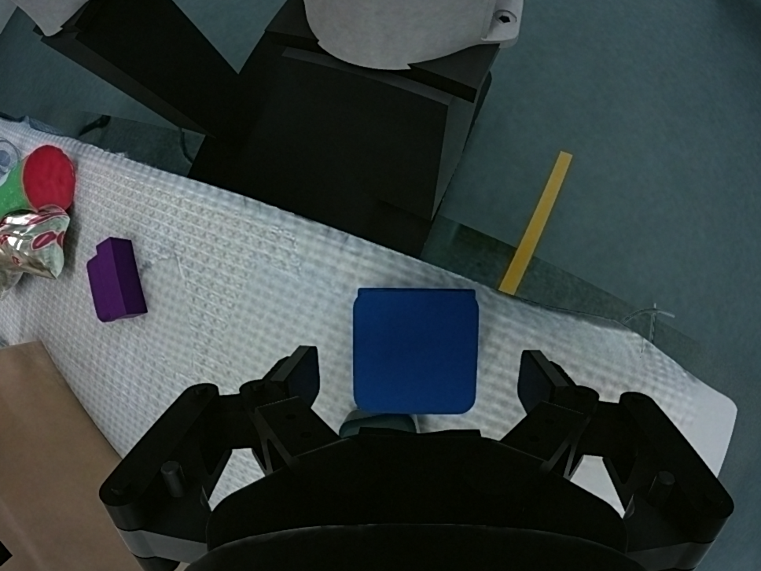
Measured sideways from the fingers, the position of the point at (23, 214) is 33.8 cm to the left.
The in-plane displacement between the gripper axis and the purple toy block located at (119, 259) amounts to 22.7 cm to the left and 4.3 cm up.
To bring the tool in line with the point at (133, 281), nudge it left.
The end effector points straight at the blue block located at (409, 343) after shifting 0.5 cm to the left and 0.3 cm up.
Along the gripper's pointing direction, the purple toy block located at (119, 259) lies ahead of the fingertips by 6.8 cm.
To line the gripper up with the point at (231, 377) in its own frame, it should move 13.3 cm to the left and 4.6 cm down.
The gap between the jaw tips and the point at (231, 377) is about 15.7 cm.
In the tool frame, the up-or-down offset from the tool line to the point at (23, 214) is 9.5 cm up.
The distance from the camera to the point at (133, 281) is 23.2 cm.
